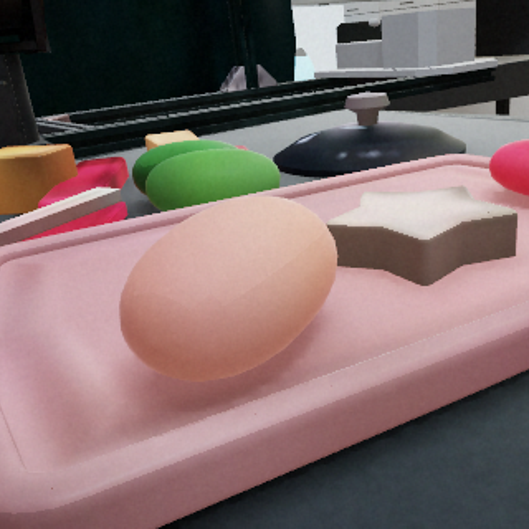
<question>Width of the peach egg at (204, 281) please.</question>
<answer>~1.3 in</answer>
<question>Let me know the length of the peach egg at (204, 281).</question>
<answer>~1.9 in</answer>
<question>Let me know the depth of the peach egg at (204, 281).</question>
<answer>~4.0 in</answer>
